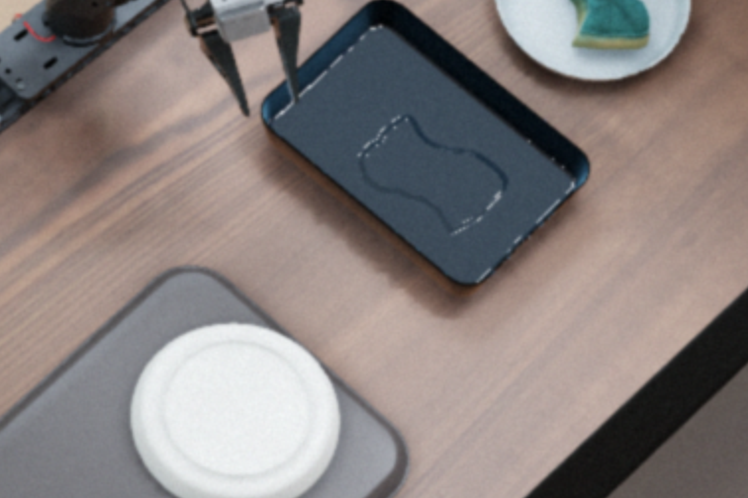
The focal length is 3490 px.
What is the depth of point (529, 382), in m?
3.152
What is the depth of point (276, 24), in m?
3.040
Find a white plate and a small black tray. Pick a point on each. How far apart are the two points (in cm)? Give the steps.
White plate: pixel (230, 447), depth ≈ 306.4 cm
Small black tray: pixel (408, 147), depth ≈ 322.8 cm
Offset across the image ≈ 32.5 cm
Depth offset = 322.8 - 306.4 = 16.4 cm
Straight-line distance = √(offset across the image² + depth offset²) = √(32.5² + 16.4²) = 36.4 cm
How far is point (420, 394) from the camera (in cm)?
314.1
